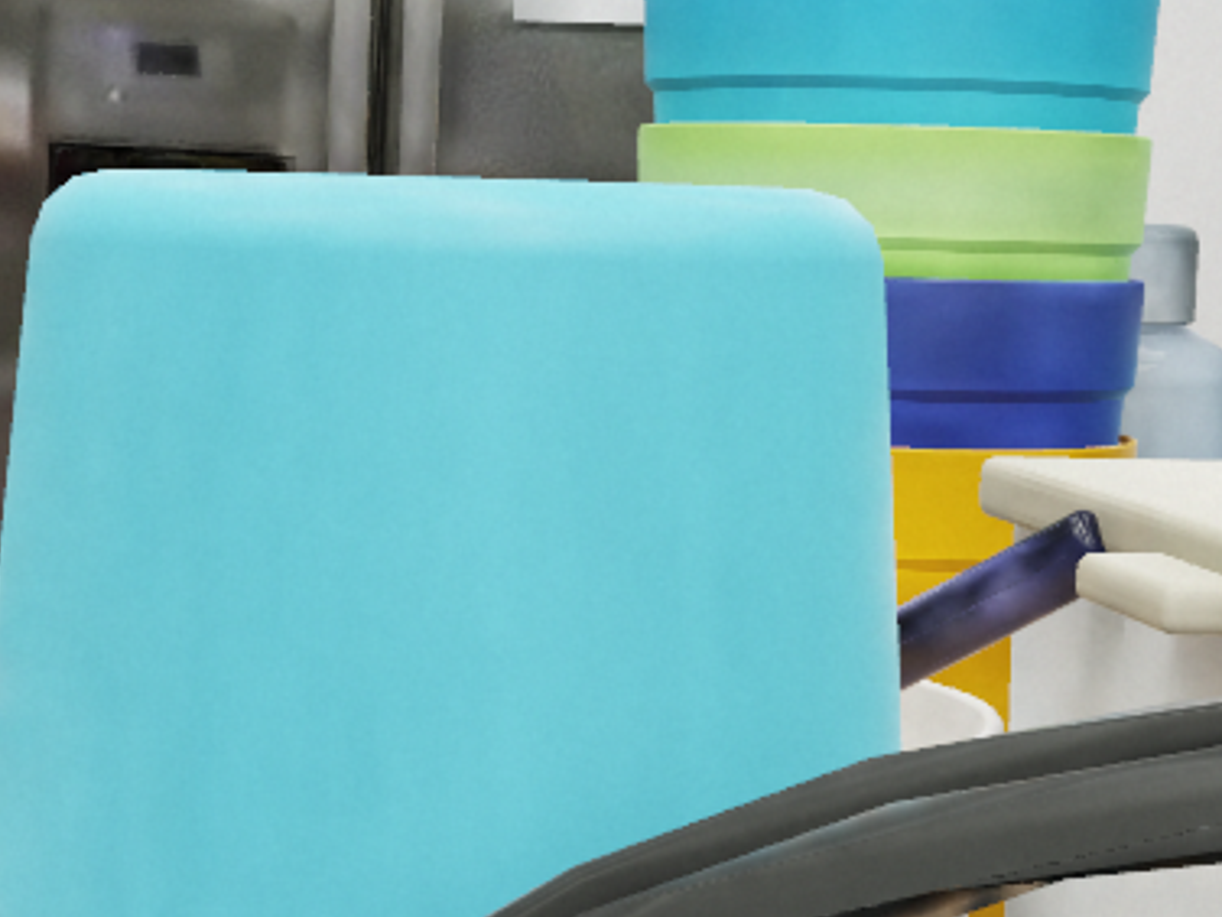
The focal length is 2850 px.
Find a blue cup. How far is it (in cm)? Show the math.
Location: (1051, 60)
Edge pixels: (643, 38), (1153, 52)
Size in the image = √((1153 − 643)² + (52 − 38)²) = 510 px
Actual size ≈ 8.4 cm
Distance from the camera = focal length × actual size / size in the image = 2850 × 8.4 / 510 = 46.9 cm
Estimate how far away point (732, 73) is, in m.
0.46
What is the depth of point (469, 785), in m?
0.16
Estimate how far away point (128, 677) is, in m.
0.16
